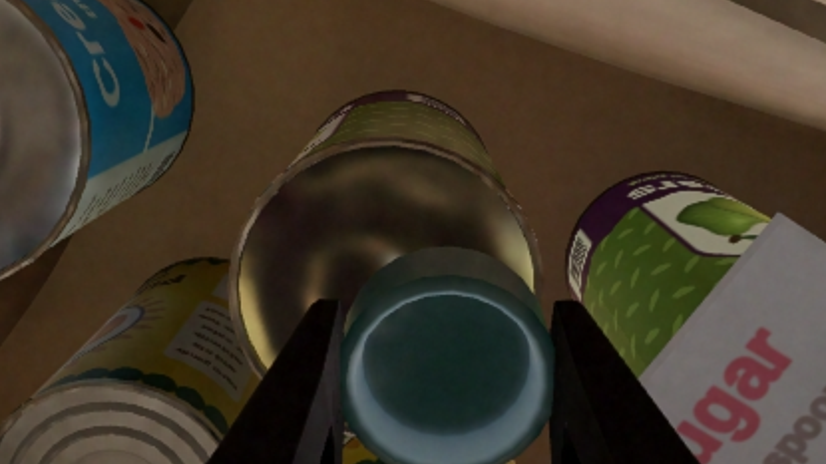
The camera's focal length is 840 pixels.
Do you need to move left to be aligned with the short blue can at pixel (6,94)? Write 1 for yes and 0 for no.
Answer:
1
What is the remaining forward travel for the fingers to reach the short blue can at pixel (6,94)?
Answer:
~64 mm
